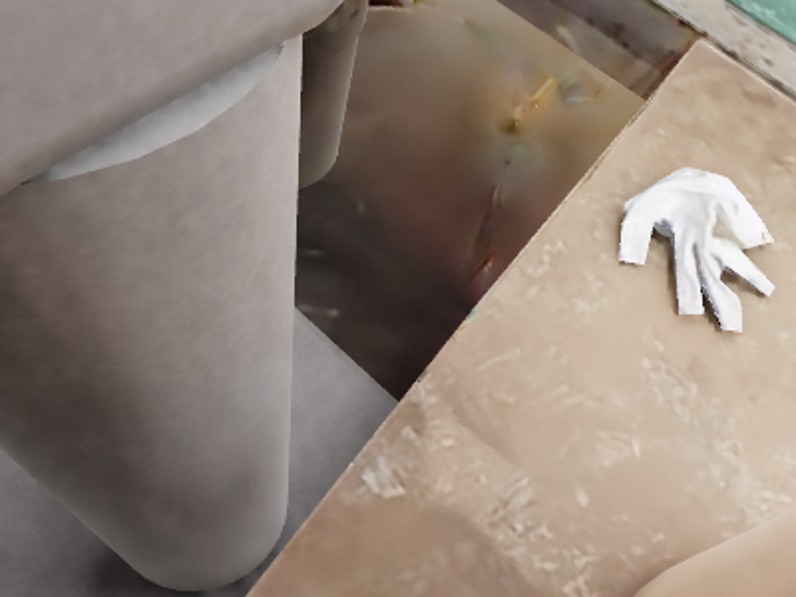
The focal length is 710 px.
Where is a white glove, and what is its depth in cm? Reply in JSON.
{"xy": [717, 233], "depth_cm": 43.3}
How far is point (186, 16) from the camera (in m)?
0.157
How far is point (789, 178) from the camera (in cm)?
49.2
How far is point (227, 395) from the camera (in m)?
0.324
